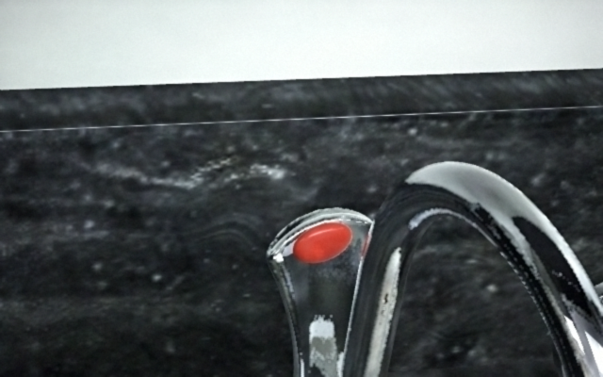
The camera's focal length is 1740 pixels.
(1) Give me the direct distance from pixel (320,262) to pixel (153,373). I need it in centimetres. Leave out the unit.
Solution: 10.1
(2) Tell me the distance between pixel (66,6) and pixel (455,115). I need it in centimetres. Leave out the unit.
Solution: 10.5
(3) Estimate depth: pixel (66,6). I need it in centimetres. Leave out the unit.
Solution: 42.7
